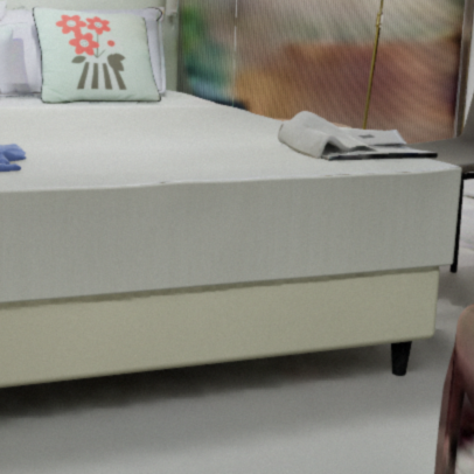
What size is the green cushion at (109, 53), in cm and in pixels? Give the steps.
Actual span ≈ 38.8 cm
Edge pixels: (40, 55), (149, 53)
Span in pixels = sqrt((149 - 40)^2 + (55 - 53)^2) = 109 px
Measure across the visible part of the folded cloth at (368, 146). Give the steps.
Actual span ≈ 39.0 cm
Edge pixels: (279, 128), (422, 158)
Span in pixels = sqrt((422 - 279)^2 + (158 - 128)^2) = 146 px
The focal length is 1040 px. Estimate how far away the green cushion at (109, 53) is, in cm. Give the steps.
Depth = focal length * actual span / span in pixels = 1040 * 38.8 / 109 = 370.2 cm
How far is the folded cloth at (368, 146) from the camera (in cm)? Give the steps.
Depth = focal length * actual span / span in pixels = 1040 * 39.0 / 146 = 277.8 cm
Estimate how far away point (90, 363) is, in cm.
219.0
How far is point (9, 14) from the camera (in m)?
3.831
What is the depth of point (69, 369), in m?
2.173
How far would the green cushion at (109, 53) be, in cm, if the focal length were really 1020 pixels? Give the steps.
Depth = focal length * actual span / span in pixels = 1020 * 38.8 / 109 = 363.1 cm
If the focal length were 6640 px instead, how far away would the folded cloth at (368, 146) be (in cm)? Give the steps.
Depth = focal length * actual span / span in pixels = 6640 * 39.0 / 146 = 1773.7 cm
